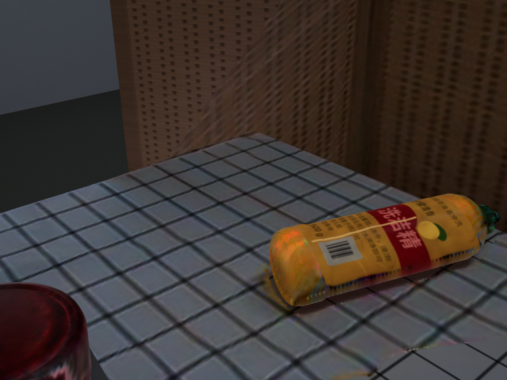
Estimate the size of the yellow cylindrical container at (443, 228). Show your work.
True size ~ 20.0 cm
Edge pixels: (271, 271), (487, 224)
Size in pixels = sqrt((487 - 271)**2 + (271 - 224)**2) = 221 px
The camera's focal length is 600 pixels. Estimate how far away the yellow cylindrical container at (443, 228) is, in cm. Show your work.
Depth = focal length * true size / size in pixels = 600 * 20.0 / 221 = 54.3 cm
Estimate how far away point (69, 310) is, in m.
0.226
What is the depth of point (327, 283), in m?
0.482
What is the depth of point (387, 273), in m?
0.509
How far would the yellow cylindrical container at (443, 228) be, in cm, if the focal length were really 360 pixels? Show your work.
Depth = focal length * true size / size in pixels = 360 * 20.0 / 221 = 32.6 cm
